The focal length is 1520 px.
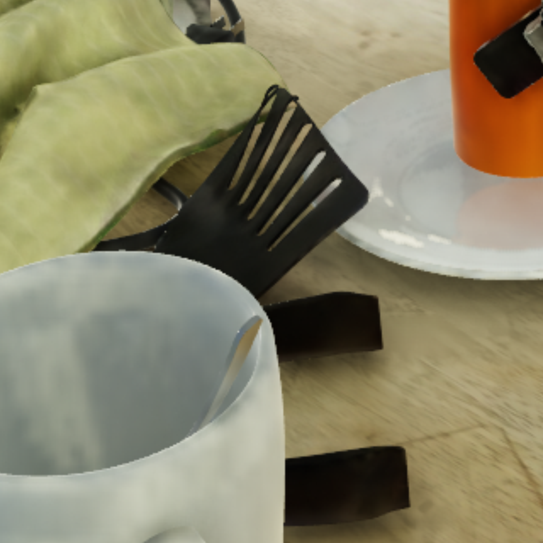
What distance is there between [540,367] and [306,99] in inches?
9.13

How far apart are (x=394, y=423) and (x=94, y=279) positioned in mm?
143

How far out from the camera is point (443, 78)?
685 mm

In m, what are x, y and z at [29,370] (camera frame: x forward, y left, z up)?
(0.422, 0.067, -0.027)

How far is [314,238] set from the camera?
1.847ft

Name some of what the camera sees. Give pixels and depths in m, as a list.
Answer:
- black slotted turner [214, 218]: 0.603 m

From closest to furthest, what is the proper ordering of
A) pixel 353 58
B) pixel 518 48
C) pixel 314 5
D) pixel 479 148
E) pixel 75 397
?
1. pixel 75 397
2. pixel 518 48
3. pixel 479 148
4. pixel 353 58
5. pixel 314 5

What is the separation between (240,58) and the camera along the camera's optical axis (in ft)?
2.188

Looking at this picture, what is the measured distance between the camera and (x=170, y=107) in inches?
25.38

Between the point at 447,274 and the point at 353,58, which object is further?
the point at 353,58

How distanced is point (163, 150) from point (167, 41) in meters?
0.092

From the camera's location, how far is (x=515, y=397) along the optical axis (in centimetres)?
51.8

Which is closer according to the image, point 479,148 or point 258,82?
point 479,148

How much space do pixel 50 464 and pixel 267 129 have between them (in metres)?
0.216

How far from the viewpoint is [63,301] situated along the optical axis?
0.415 meters

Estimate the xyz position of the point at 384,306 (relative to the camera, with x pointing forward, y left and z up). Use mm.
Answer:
(570, -42, -13)

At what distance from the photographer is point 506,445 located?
49.8 cm

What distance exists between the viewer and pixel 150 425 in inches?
17.21
